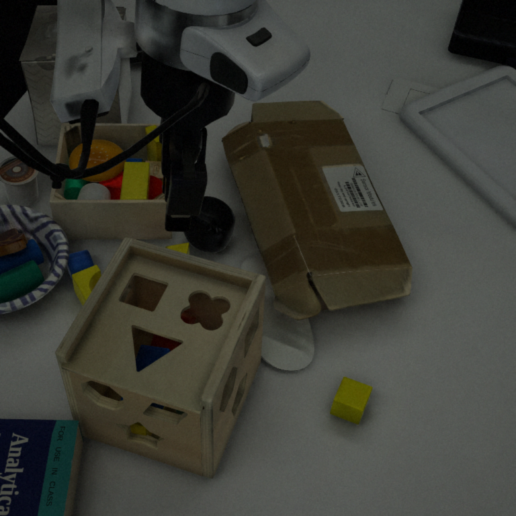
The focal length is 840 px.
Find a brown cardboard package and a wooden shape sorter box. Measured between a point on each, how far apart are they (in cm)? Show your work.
Brown cardboard package: at (328, 264), depth: about 87.8 cm
Wooden shape sorter box: at (140, 277), depth: about 81.3 cm
Difference across the image: about 18.6 cm
Depth difference = 87.8 - 81.3 = 6.5 cm
Distance = sqrt(difference across the image^2 + depth difference^2) = sqrt(18.6^2 + 6.5^2) = 19.7 cm
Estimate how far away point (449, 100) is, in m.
1.14
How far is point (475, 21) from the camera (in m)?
1.17
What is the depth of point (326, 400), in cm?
84.5
